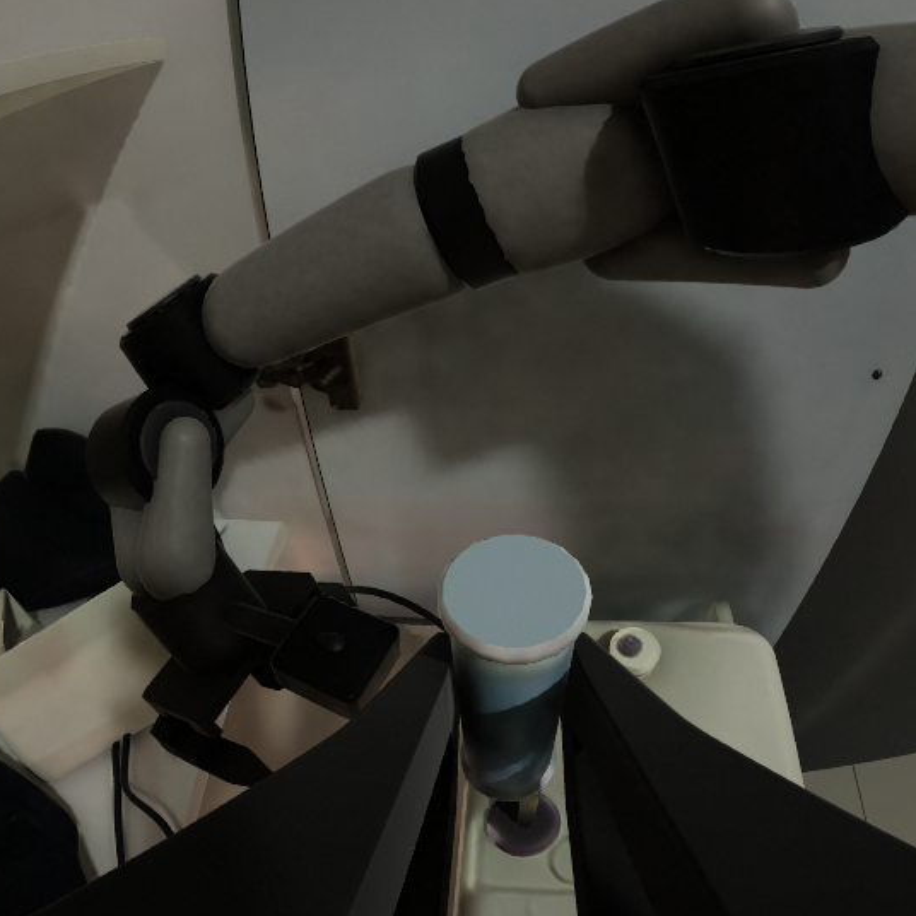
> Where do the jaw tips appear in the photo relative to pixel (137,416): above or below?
below
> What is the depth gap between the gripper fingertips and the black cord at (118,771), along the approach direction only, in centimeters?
14.6
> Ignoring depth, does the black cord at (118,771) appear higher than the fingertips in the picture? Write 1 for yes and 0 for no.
0
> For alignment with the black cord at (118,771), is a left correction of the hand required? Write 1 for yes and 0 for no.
1
